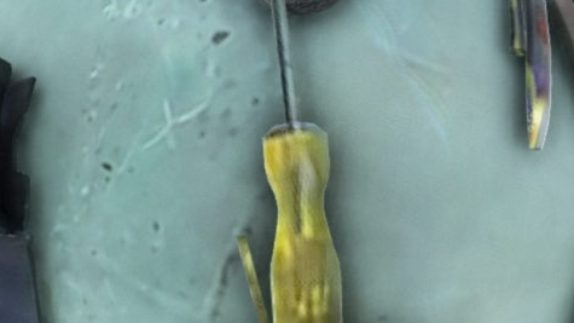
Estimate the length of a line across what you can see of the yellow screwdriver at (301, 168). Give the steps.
Physical size ~ 1.6 cm
Endpoints: (266, 170), (329, 167)
Apparent size = sqrt((329 - 266)**2 + (170 - 167)**2) = 63 px
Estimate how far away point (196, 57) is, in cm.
10.9
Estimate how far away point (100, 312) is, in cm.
10.7
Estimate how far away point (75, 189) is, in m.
0.113
